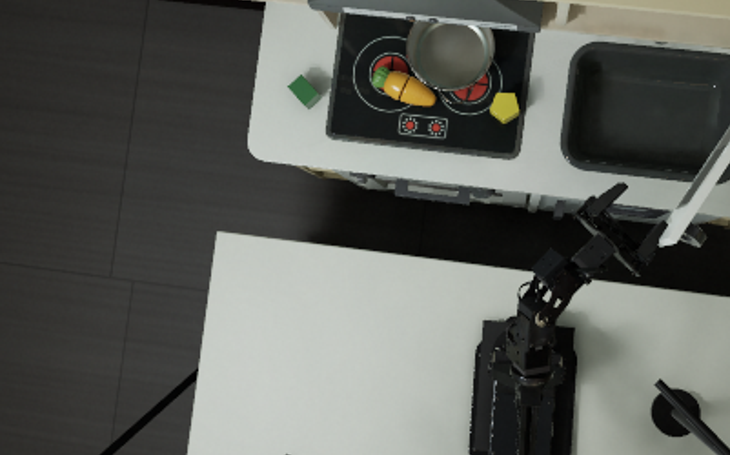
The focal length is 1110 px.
Report the depth value at the toy carrot at (423, 95). Roughly is fine. Answer in a sentence.
Along the camera's viewing axis, the toy carrot at (423, 95) is 1.5 meters out.
Distance, point (638, 375) to the toy carrot at (423, 95)? Roughly is fine. Answer in a sentence.
The distance separating point (638, 375) and the toy carrot at (423, 95) is roughly 0.5 meters.
Could you estimate how far the green block at (304, 93) is from the camera? Roughly is fine. Answer in a sentence.
Seen from the camera, the green block at (304, 93) lies at a depth of 1.6 meters.
